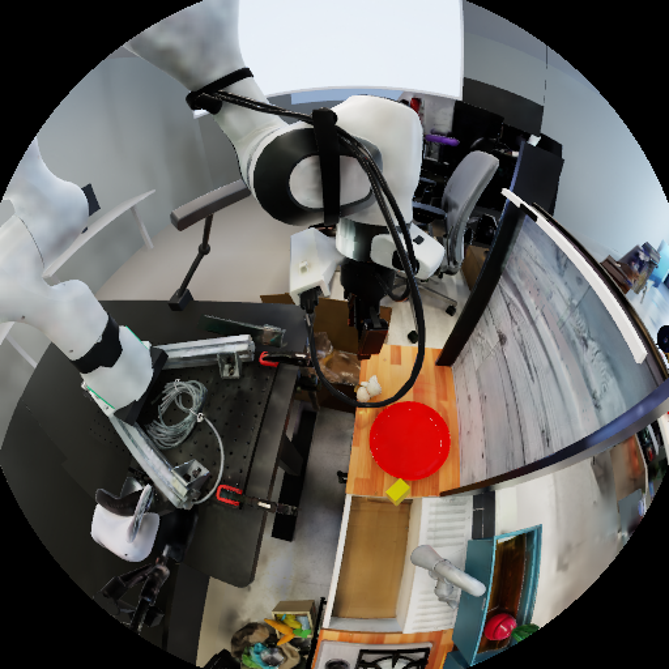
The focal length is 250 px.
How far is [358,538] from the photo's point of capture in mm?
424

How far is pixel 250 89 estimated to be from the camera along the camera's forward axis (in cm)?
15.6

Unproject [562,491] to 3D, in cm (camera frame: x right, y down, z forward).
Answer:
(118.9, 82.1, 70.0)

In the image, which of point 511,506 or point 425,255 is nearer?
point 425,255

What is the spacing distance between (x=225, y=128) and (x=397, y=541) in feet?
2.592

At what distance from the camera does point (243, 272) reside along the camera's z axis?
6.430 ft

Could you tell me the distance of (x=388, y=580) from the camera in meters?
0.348

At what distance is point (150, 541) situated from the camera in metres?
0.191

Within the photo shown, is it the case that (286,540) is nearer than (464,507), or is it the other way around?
(464,507)

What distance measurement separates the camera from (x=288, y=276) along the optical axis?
1880mm

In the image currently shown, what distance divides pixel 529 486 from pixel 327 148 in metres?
1.448

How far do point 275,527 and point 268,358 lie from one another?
789 millimetres

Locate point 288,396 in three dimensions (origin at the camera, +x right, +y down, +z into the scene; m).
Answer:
(-0.085, 0.113, 0.437)

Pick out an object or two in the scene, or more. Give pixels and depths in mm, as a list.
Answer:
- small white toy (373,386): 546 mm
- red plate (400,427): 512 mm
- grey tap (456,576): 169 mm

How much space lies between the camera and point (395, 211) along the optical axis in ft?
0.479

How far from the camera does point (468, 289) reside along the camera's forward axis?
1.729 m

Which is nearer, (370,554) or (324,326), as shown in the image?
(370,554)

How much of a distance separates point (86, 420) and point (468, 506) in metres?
0.930
